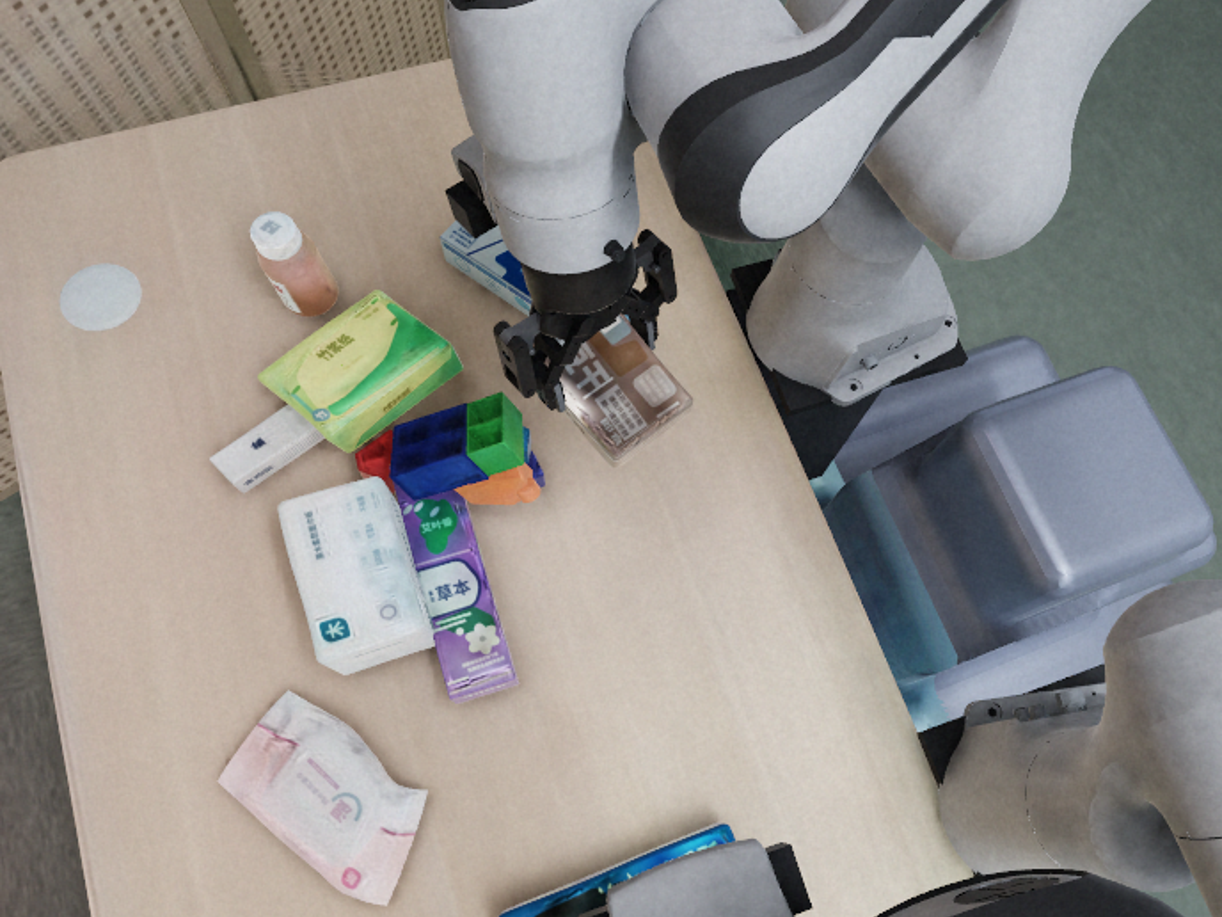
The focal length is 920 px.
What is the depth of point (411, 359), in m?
0.840
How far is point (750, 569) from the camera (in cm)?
88.3
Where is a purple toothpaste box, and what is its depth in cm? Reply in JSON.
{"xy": [452, 598], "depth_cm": 80.7}
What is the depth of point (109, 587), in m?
0.823
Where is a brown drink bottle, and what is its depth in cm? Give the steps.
Pixel: (308, 274)
Opposite edges: (276, 289), (324, 261)
Size in pixels = √((324 - 276)² + (289 - 261)²) = 56 px
Real size ≈ 5.2 cm
Depth = focal length · real size / size in pixels = 920 · 5.2 / 56 = 85.4 cm
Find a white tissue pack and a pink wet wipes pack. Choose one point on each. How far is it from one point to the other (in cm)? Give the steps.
White tissue pack: pixel (324, 544), depth ≈ 77.4 cm
Pink wet wipes pack: pixel (349, 848), depth ≈ 74.5 cm
Gap in the image plane ≈ 24.5 cm
Depth gap = 77.4 - 74.5 = 2.9 cm
Straight-line distance = √(gap in the image plane² + depth gap²) = √(24.5² + 2.9²) = 24.7 cm
